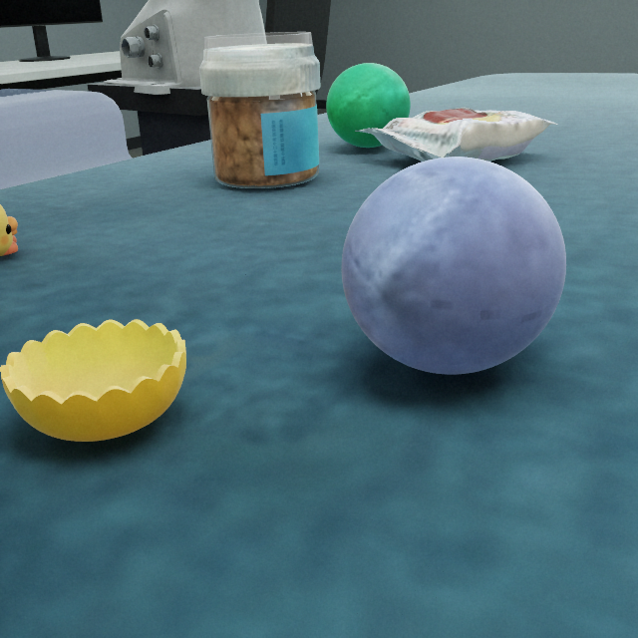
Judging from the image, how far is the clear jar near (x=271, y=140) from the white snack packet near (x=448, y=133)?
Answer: about 0.11 meters
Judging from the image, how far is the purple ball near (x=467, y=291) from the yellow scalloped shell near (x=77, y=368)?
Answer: about 0.11 meters
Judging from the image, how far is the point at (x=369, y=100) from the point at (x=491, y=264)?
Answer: about 0.38 meters
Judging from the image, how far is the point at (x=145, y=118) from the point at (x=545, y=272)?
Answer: about 0.79 meters
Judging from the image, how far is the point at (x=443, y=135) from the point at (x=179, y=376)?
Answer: about 0.33 meters
